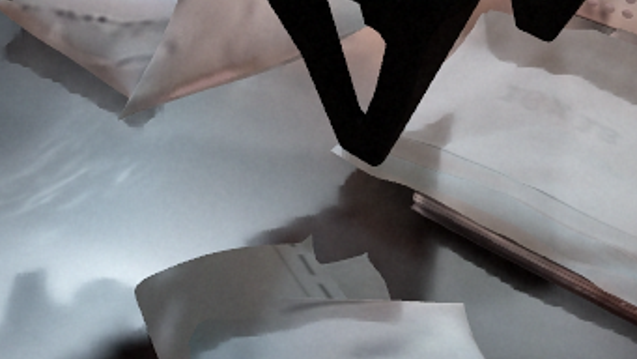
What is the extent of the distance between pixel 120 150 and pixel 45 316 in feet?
0.398

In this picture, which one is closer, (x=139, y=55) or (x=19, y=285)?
(x=19, y=285)

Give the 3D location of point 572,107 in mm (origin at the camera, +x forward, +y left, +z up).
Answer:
(605, -145, 41)

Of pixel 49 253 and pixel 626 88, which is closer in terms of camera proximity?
pixel 49 253

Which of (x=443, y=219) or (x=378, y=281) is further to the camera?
(x=443, y=219)

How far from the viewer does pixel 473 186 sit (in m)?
0.527

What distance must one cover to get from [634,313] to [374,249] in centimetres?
12.6

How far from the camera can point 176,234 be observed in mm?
529

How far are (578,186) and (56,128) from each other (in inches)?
11.16

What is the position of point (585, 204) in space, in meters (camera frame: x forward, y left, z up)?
(0.524, -0.132, -0.012)

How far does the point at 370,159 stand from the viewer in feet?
0.997

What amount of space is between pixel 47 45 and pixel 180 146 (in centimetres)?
12.9

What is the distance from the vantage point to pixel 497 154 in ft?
1.827

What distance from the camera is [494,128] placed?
586mm

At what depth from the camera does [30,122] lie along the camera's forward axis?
59.0 centimetres

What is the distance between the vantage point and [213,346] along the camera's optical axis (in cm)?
41.9

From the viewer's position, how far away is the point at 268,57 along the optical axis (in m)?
0.412
